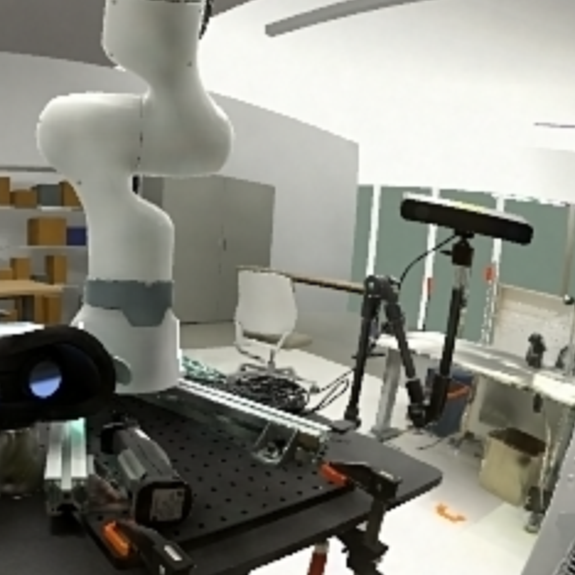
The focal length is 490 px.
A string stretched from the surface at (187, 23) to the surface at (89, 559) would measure 54.8 cm.
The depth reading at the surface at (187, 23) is 48.9 cm.
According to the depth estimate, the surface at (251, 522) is 41.2 cm from the camera.
